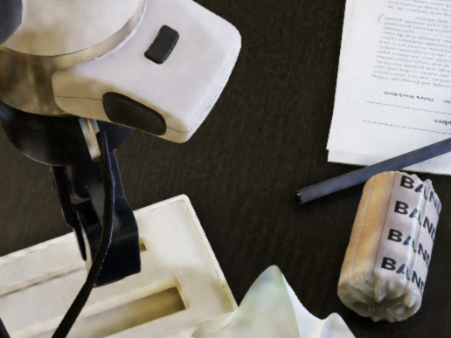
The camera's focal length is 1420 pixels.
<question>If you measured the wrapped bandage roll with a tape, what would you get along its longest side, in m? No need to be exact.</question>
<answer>About 0.09 m</answer>
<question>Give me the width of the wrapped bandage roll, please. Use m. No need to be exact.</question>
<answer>About 0.05 m</answer>
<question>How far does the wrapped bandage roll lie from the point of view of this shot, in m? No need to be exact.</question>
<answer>About 0.81 m</answer>
